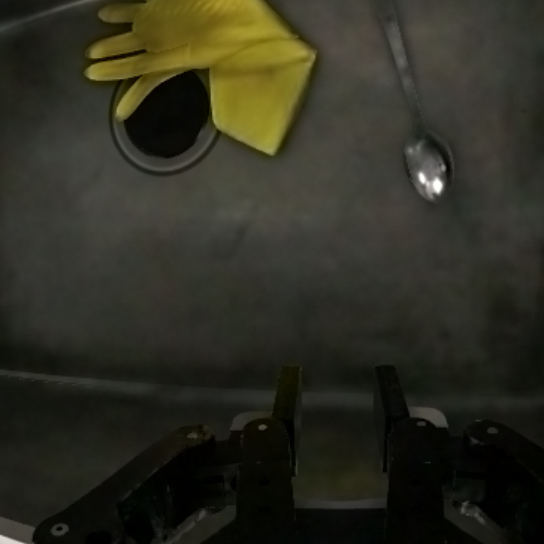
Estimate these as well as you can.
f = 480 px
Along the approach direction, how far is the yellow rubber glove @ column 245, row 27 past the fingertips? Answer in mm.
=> 243 millimetres.
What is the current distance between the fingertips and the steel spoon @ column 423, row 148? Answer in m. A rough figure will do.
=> 0.26 metres.
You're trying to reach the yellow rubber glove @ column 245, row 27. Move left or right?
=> Left.
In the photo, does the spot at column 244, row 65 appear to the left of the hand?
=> Yep.
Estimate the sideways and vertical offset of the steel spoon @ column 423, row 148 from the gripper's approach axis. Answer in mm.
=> Right by 69 millimetres, then up by 84 millimetres.
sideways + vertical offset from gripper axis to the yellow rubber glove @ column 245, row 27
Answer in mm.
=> Left by 74 millimetres, then up by 187 millimetres.
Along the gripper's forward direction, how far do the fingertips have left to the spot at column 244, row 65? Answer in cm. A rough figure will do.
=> 25 centimetres.
